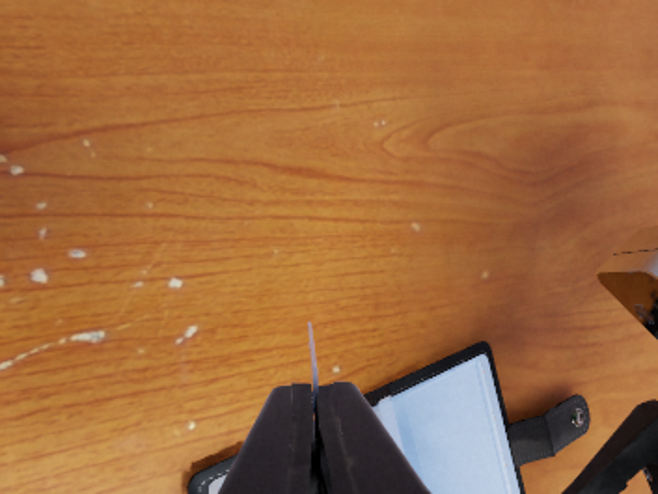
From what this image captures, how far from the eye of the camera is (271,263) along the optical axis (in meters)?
0.249

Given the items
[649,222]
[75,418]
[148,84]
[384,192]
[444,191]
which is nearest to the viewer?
[75,418]

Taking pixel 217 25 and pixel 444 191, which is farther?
pixel 444 191

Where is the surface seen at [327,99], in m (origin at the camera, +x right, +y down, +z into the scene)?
(-0.001, -0.061, 0.273)

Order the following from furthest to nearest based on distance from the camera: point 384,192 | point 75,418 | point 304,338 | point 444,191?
point 444,191 > point 384,192 > point 304,338 > point 75,418

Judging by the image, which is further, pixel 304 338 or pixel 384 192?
pixel 384 192

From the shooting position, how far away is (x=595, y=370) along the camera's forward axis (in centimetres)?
35.6

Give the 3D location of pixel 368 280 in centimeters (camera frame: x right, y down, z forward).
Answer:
(1.6, 1.4, 27.5)

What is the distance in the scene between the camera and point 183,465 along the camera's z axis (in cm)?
22.0

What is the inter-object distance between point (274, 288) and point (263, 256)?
0.013 metres

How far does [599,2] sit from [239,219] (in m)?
0.275

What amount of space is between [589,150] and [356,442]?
33.8cm

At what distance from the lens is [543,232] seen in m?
0.343

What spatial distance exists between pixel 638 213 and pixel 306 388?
356mm

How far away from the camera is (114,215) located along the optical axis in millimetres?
216

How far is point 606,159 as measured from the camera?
382 mm

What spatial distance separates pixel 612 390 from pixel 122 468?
0.271 metres

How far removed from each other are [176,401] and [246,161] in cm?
9.2

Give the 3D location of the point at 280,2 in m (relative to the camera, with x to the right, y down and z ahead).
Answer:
(-0.020, -0.098, 0.264)

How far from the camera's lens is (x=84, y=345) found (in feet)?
0.675

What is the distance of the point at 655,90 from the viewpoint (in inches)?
16.47

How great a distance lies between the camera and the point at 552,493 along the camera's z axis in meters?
0.327
